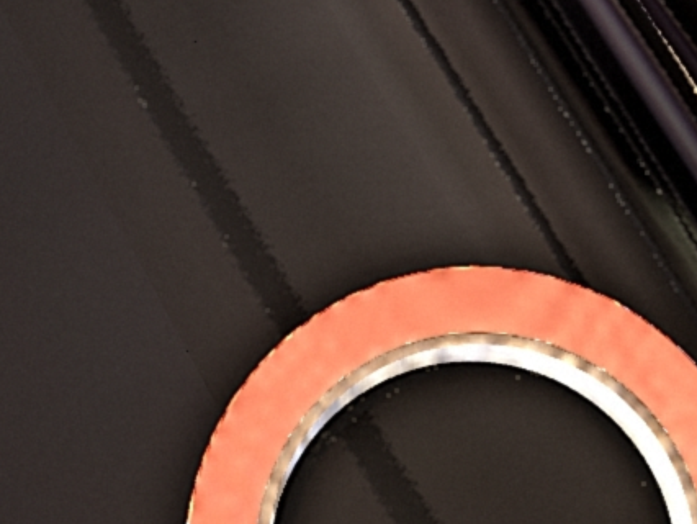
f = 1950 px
| the spot at (642,120)–the orange tape roll at (552,323) distance | 53 mm |
| the spot at (210,356) camera depth | 358 mm |
| depth at the orange tape roll at (552,323) | 338 mm |
| the spot at (174,82) depth from viewpoint | 367 mm |
| the spot at (544,280) depth | 340 mm |
| the spot at (606,69) range from camera | 372 mm |
